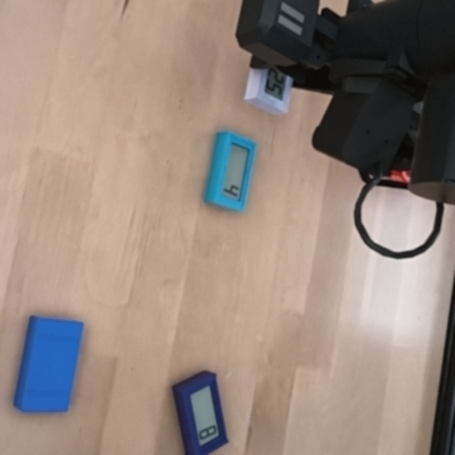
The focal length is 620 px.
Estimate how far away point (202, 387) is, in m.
0.49
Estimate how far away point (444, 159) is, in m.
0.33
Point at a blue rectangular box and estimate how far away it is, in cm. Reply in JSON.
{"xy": [38, 384], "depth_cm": 40.4}
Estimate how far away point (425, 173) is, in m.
0.33
